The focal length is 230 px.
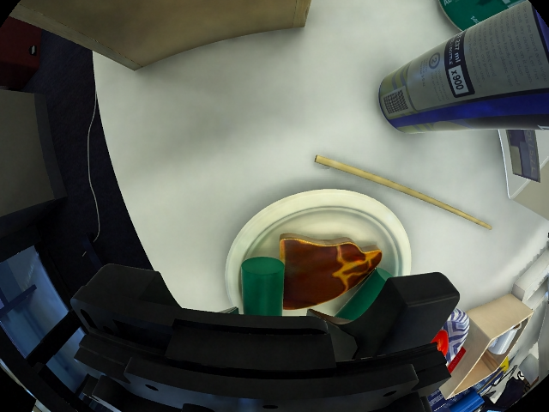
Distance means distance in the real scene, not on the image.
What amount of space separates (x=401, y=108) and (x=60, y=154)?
5.010ft

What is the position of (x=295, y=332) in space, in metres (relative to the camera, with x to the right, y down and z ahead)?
(0.004, 0.023, 0.036)

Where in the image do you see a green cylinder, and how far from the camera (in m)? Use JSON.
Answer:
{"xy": [256, 288], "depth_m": 0.136}

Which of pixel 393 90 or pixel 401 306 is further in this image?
pixel 393 90

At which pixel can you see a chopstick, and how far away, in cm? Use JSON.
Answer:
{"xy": [408, 191], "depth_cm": 15.5}

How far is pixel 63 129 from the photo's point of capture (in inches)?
32.48

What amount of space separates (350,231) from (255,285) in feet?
0.268

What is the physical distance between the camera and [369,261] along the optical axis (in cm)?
15.9

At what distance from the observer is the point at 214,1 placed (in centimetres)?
8.4

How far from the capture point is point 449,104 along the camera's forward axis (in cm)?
7.5

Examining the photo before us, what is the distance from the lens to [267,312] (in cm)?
14.0

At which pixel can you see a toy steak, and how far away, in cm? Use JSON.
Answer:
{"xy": [316, 284], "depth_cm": 16.3}

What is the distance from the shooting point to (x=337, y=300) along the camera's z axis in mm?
180

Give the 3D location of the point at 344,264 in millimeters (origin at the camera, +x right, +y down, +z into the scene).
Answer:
(52, 44, 159)

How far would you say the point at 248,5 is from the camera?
0.095m

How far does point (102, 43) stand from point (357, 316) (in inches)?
10.20

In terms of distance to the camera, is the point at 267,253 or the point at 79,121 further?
the point at 79,121

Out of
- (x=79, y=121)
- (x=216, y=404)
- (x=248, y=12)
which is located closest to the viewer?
(x=216, y=404)

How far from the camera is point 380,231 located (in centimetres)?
15.7

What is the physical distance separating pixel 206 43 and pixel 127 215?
106.8 centimetres
